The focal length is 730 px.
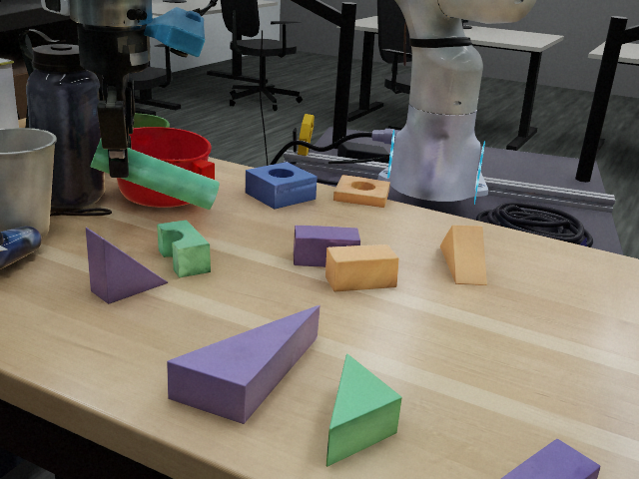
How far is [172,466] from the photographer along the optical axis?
1.911 ft

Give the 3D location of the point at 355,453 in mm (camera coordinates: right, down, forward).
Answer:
(29, 170, 578)

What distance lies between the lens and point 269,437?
1.931ft

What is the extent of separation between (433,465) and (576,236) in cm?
70.8

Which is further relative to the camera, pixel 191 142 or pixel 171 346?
pixel 191 142

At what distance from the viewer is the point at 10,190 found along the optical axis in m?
0.833

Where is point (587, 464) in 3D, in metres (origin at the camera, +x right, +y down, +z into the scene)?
(0.194, 0.163, 0.526)

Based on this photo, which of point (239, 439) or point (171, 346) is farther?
point (171, 346)

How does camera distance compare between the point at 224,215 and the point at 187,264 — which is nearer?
the point at 187,264

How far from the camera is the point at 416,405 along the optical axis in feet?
2.095

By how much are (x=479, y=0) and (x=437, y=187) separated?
0.967 ft

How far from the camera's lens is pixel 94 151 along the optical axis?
0.967m

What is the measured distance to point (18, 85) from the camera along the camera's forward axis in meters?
1.669

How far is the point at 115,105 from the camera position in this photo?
2.576 feet

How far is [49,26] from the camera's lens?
190.2 cm

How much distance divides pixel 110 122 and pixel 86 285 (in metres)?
0.181

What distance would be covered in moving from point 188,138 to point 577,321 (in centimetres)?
60.4
